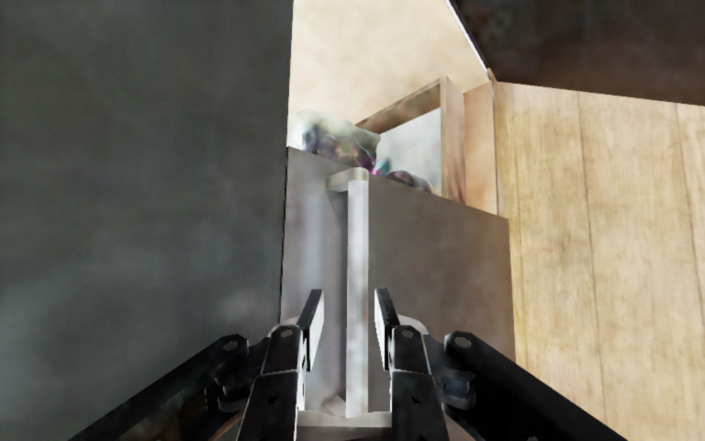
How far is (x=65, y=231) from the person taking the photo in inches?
3.09

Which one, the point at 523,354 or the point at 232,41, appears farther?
the point at 523,354

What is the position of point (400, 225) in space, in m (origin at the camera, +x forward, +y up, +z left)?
(0.226, -0.005, -0.051)

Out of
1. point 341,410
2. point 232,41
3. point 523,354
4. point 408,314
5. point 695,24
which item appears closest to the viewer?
point 232,41

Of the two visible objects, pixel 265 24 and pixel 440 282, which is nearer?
pixel 265 24

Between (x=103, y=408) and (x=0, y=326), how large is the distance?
4.4 centimetres

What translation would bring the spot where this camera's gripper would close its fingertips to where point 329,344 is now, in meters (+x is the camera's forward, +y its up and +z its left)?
(0.028, -0.041, 0.015)

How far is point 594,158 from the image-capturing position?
525 millimetres

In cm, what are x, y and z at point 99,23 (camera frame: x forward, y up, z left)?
(8.7, 8.0, 10.3)

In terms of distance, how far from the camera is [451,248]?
1.012 feet

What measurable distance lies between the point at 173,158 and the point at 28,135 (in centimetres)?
3.9

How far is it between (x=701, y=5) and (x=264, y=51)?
0.49 m

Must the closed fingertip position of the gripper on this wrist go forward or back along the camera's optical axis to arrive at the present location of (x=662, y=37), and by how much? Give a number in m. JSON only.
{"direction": "forward", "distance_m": 0.166}

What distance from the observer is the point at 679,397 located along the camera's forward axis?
419mm

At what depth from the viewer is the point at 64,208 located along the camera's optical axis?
7.9cm

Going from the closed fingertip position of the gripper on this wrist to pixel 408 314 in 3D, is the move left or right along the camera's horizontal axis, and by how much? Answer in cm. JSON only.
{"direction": "right", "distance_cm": 6.2}

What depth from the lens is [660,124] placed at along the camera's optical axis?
45.9cm

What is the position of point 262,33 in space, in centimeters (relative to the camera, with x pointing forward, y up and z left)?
(13.4, 11.7, 5.7)

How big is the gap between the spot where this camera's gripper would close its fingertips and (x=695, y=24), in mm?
531

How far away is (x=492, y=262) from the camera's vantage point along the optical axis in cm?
44.1

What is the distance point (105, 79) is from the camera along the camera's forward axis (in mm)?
87

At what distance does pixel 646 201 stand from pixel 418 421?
2.477 feet

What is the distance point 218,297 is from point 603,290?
2.528 ft

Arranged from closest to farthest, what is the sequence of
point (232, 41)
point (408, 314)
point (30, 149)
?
1. point (30, 149)
2. point (232, 41)
3. point (408, 314)

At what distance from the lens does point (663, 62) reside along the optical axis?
1.077 feet

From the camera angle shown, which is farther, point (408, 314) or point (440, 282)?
point (440, 282)

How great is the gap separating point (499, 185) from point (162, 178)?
792 millimetres
